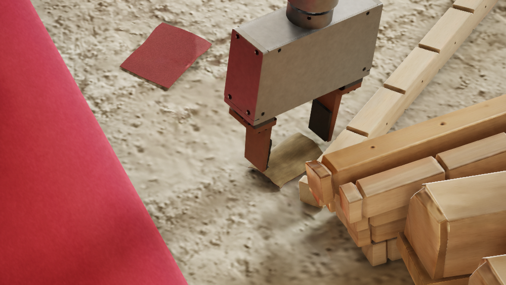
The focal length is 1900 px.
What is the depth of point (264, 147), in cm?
175.8
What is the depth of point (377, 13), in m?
1.74
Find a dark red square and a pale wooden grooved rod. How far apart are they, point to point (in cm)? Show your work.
Dark red square: at (165, 56), depth ≈ 195.2 cm
Pale wooden grooved rod: at (425, 61), depth ≈ 188.0 cm
Offset across the image ≈ 26.0 cm
Depth offset = 195.2 − 188.0 = 7.2 cm
Straight-line distance = √(offset across the image² + depth offset²) = √(26.0² + 7.2²) = 27.0 cm
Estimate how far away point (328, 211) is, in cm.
176.2
